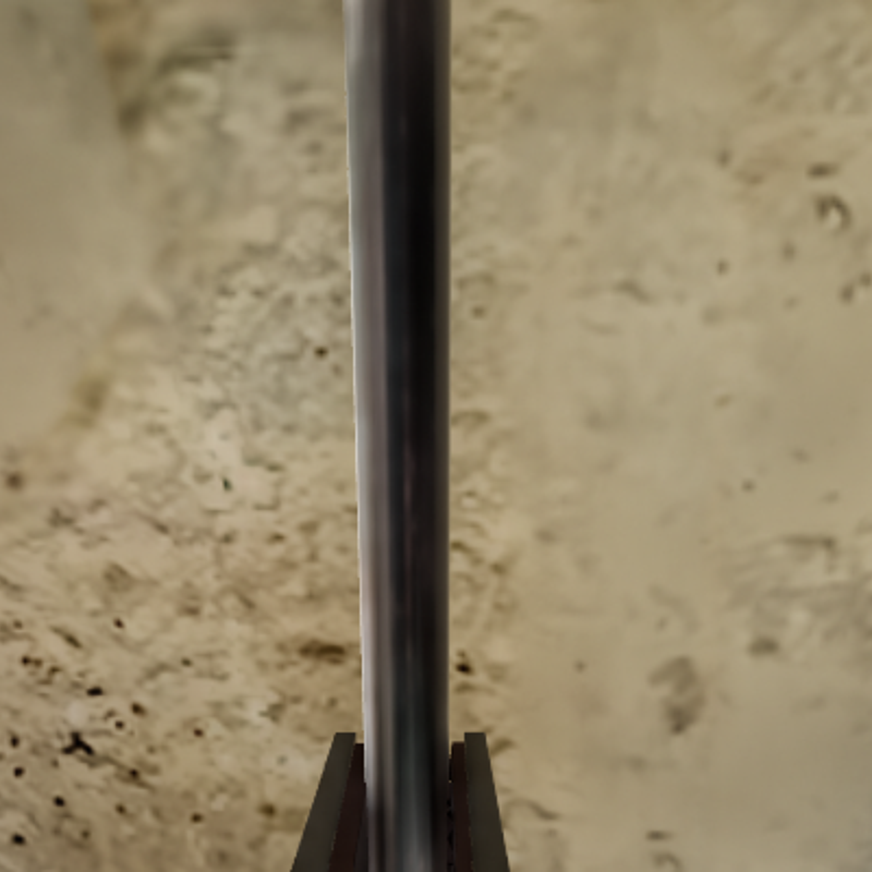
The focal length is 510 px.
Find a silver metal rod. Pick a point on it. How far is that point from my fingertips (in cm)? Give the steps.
Where the fingertips would meet: at (410, 789), depth ≈ 8.3 cm
Silver metal rod: at (404, 221), depth ≈ 5.6 cm
Forward = object depth - fingertip depth = 5.6 - 8.3 = -2.7 cm
Right of the fingertips ≈ 0.1 cm
Down from the fingertips ≈ -8.2 cm
Straight-line distance = √(forward² + right² + down²) = √((-2.7)² + 0.1² + (-8.2)²) = 8.6 cm
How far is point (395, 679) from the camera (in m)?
0.066
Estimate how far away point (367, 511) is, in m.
0.063
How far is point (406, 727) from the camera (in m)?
0.067
